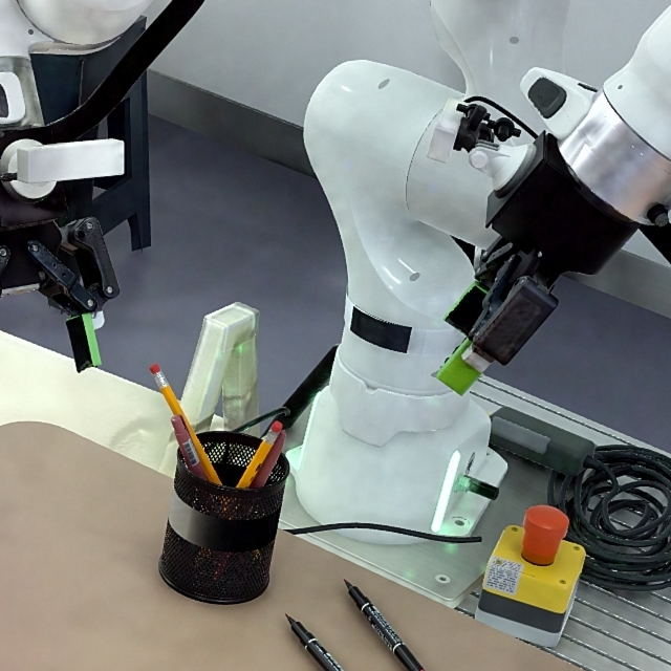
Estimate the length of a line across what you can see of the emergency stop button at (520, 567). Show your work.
Actual size ~ 8.0 cm
Edge pixels: (489, 558), (577, 585)
Size in pixels = sqrt((577 - 489)**2 + (585 - 558)**2) = 92 px
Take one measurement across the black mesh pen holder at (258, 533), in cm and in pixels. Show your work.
Actual size ~ 12.8 cm
Edge pixels: (209, 603), (238, 432)
Size in pixels = sqrt((238 - 209)**2 + (603 - 432)**2) = 173 px
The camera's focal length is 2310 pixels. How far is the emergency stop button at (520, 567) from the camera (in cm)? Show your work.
Depth = focal length * actual size / size in pixels = 2310 * 8.0 / 92 = 200.9 cm
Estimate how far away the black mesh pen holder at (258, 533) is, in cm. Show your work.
Depth = focal length * actual size / size in pixels = 2310 * 12.8 / 173 = 170.9 cm
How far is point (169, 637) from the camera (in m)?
1.620
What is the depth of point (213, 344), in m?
2.154
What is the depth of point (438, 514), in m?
2.001
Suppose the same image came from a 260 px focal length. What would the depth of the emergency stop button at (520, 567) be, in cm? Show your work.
Depth = focal length * actual size / size in pixels = 260 * 8.0 / 92 = 22.6 cm
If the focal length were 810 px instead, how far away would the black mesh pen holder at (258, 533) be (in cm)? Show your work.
Depth = focal length * actual size / size in pixels = 810 * 12.8 / 173 = 59.9 cm
